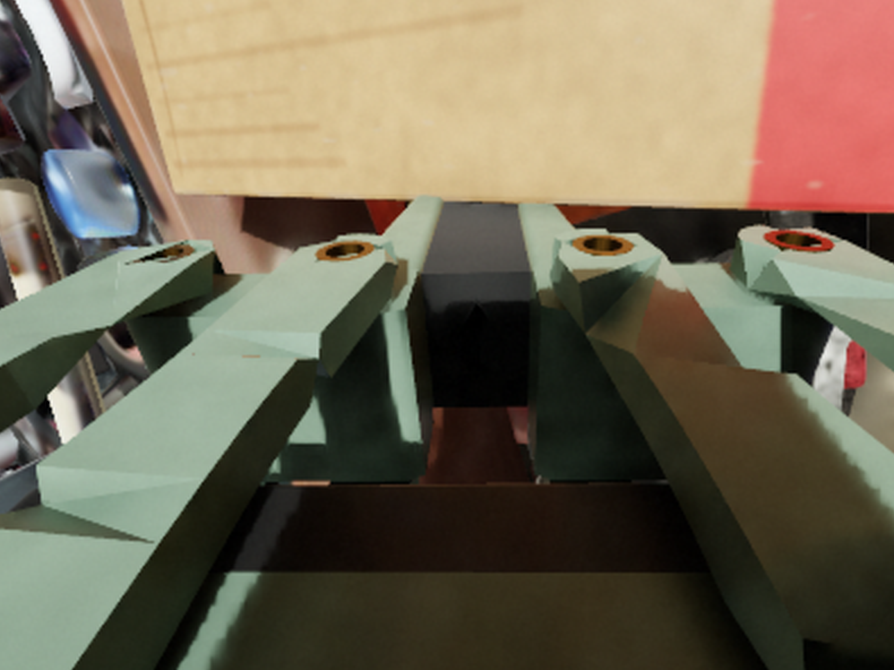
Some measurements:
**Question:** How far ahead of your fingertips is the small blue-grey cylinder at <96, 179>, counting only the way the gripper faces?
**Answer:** 9.7 centimetres.

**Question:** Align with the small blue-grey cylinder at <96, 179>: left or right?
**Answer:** Left.

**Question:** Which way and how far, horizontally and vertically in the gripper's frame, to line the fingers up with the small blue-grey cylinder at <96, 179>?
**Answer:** 16.8 centimetres left / 1.0 centimetres down.

